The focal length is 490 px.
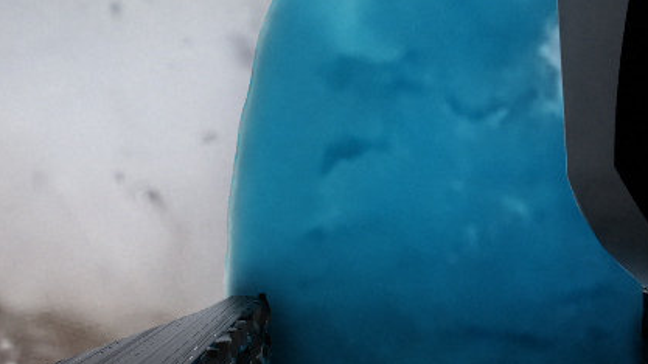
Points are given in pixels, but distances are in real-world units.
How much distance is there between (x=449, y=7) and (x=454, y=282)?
1.81 inches

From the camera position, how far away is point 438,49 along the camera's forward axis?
0.080 m

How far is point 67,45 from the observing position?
118mm

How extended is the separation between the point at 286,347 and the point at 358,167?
1.33 inches

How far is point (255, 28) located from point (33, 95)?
57mm

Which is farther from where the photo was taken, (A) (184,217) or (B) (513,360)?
(A) (184,217)

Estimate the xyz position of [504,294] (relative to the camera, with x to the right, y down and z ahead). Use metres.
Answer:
(0.030, 0.019, 0.080)

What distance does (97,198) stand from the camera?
129mm

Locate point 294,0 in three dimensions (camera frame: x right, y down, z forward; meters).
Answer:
(-0.005, -0.030, 0.082)

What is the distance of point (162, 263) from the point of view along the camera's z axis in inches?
5.22

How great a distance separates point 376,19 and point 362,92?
0.012m

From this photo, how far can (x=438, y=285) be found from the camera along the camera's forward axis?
0.081 meters

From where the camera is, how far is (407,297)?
82 mm

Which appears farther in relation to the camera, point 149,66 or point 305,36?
point 149,66

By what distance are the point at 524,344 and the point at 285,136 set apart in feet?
0.176

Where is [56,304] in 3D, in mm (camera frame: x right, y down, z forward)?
(-71, 33, 133)

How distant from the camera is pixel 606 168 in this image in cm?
1.6

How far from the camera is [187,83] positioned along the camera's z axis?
12.3 cm

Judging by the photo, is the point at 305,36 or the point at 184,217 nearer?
the point at 305,36

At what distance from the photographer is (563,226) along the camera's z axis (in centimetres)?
7.9
